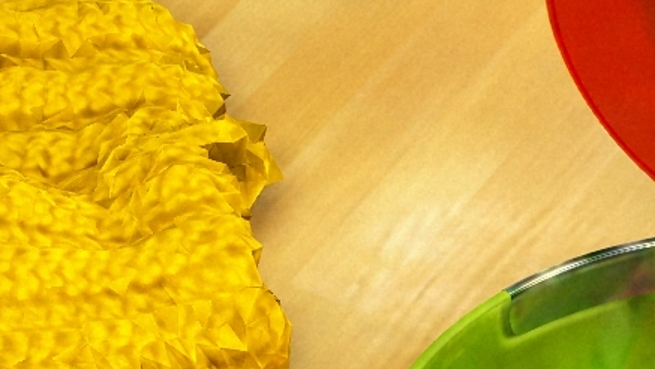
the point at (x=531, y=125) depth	43.7 inches.
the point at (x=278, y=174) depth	42.2 inches.
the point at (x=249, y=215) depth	41.9 inches.
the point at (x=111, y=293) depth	39.0 inches.
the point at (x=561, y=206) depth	42.6 inches.
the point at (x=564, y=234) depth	42.2 inches.
